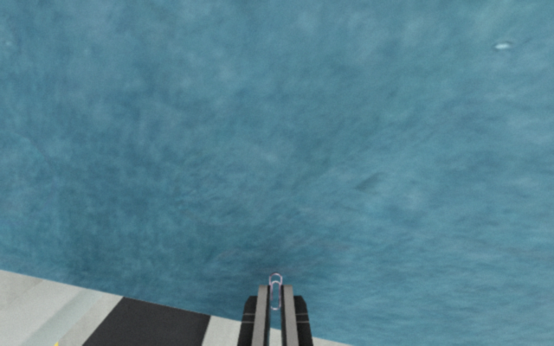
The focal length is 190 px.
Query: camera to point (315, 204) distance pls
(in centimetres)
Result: ~16.7 centimetres
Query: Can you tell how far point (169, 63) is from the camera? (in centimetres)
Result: ~13.6 centimetres
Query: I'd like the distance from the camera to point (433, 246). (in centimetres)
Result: ~18.0 centimetres
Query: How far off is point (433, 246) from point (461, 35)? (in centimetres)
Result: ~17.0 centimetres
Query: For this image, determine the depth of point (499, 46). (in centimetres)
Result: ~13.4 centimetres
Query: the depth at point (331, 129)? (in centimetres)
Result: ~14.9 centimetres
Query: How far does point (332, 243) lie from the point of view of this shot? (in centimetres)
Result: ~17.8 centimetres
